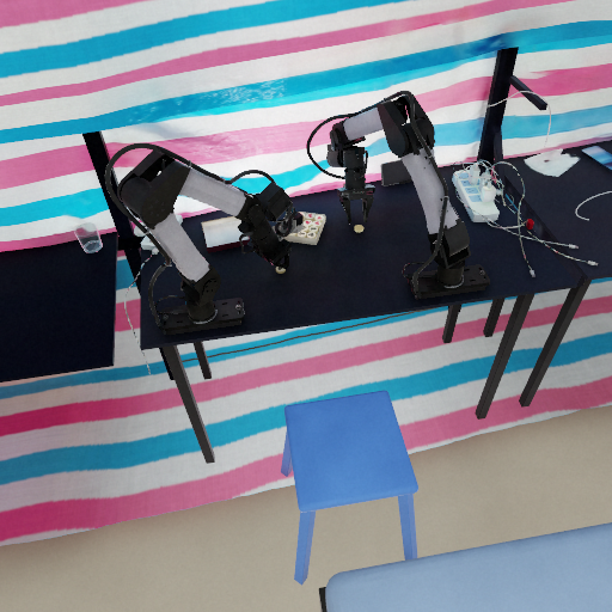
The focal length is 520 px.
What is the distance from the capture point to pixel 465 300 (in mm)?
1294

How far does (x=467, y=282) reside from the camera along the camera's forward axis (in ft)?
4.25

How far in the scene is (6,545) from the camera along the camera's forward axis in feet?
5.42

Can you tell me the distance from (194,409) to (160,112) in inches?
32.86

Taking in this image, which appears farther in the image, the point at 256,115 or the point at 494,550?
the point at 256,115

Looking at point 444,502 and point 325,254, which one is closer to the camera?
point 325,254

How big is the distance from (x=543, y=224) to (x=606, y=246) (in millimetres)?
175

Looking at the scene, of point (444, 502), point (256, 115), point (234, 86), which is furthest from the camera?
point (444, 502)

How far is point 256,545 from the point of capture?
5.316 feet

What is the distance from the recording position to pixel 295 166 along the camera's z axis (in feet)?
5.01

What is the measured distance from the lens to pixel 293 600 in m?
1.51

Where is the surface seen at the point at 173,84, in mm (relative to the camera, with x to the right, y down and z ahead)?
(-324, -545, 1273)

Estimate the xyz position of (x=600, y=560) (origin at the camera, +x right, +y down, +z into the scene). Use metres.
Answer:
(0.630, 0.543, 1.109)

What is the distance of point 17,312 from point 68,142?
1.513ft

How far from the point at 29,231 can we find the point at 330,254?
86.0 centimetres

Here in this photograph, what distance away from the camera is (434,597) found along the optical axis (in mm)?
1073

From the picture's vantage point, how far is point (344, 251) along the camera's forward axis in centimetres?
143.9
